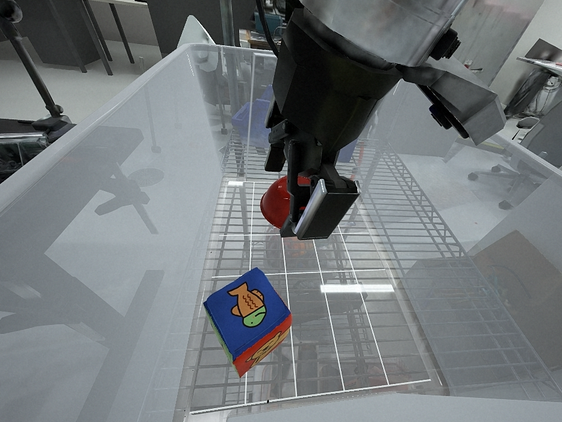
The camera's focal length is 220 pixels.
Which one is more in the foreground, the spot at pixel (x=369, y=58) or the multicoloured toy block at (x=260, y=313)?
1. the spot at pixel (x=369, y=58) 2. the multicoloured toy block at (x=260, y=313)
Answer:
1
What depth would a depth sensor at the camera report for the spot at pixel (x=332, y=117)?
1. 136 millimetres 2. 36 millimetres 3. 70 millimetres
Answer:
1
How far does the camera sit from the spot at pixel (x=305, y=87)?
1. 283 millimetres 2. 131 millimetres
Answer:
2
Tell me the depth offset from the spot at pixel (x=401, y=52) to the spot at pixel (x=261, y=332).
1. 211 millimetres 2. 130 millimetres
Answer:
2
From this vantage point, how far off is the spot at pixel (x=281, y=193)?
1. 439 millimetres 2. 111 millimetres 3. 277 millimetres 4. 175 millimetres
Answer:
1
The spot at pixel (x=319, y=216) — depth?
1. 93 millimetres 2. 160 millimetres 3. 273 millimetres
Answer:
2
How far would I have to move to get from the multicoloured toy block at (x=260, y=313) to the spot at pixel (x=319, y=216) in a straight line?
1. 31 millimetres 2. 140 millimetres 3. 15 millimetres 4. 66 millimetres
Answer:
2
